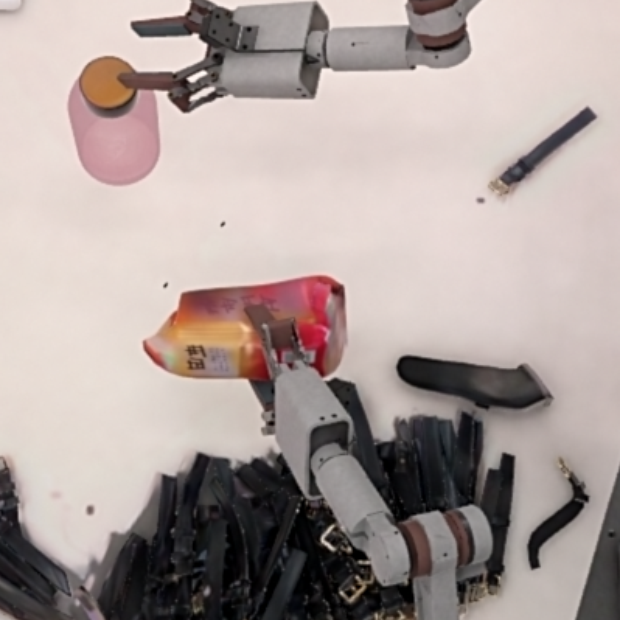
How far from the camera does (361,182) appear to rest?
1550mm

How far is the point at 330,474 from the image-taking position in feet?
3.58

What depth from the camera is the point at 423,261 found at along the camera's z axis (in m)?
1.53

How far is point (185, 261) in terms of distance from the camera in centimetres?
150.6

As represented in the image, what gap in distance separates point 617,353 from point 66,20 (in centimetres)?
76.8

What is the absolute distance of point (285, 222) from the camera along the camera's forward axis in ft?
5.02

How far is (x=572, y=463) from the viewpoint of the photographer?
1.48 meters

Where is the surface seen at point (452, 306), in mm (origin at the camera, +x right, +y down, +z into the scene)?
(168, -4, 1519)

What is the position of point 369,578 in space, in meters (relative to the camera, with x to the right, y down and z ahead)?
(0.064, 0.290, 1.392)

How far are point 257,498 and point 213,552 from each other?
3.35 inches

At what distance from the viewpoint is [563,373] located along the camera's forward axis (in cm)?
150.8

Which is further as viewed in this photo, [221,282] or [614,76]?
[614,76]

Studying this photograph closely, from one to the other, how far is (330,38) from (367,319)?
422 millimetres

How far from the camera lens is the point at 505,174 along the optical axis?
1.56m

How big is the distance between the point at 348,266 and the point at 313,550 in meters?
0.34
